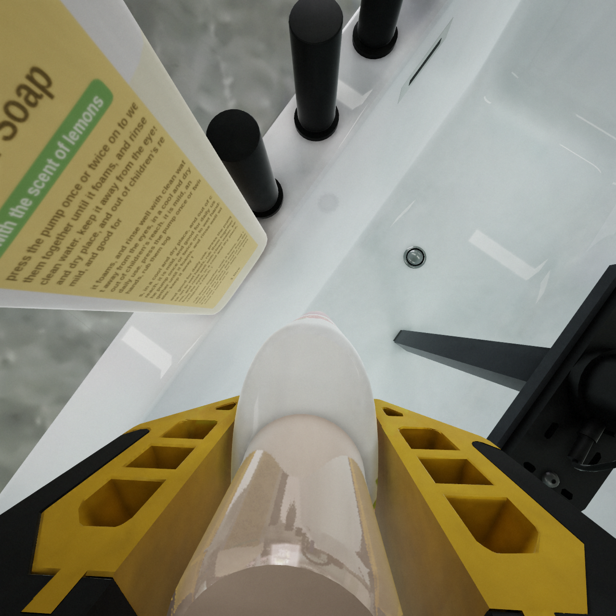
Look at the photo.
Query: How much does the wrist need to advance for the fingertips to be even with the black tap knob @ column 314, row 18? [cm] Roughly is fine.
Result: Roughly 16 centimeters.
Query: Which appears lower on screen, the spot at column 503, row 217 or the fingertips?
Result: The fingertips.
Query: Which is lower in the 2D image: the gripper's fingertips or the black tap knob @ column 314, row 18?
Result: The gripper's fingertips.
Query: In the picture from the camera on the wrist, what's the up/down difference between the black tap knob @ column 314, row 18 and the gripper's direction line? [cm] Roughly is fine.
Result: Up by 18 centimeters.
